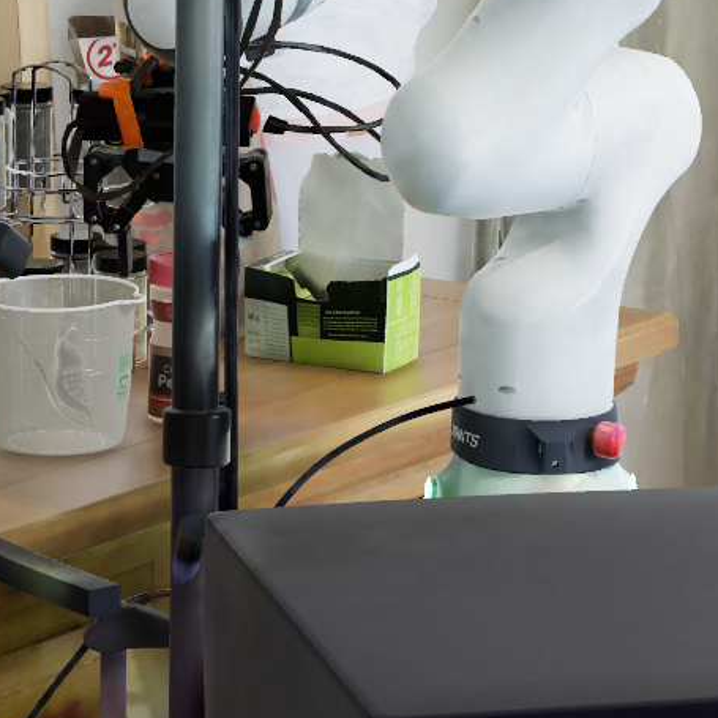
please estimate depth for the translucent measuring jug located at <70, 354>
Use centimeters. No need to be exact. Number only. 290
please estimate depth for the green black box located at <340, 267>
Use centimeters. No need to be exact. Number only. 330
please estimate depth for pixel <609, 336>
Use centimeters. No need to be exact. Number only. 269
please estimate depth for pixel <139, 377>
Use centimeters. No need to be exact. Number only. 320
